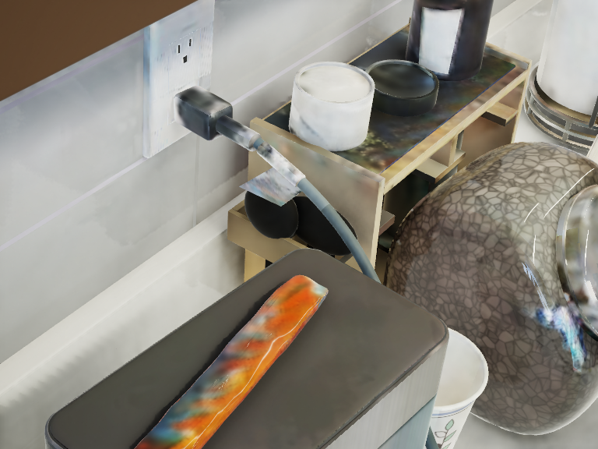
Question: Estimate depth: the long orange bar seen at 188,425. (in centimeters)
Answer: I'd estimate 66.5 centimetres.

Question: Could you estimate how far the black round disc seen at 411,85 is from the camera? (in centimeters)
Answer: Roughly 101.4 centimetres.

Question: i need the depth for the white cylindrical container seen at 319,115
(in centimeters)
Answer: Its depth is about 93.1 centimetres.

Question: Depth of point 355,291 from the viewer? (in centimeters)
Answer: I'd estimate 78.4 centimetres.

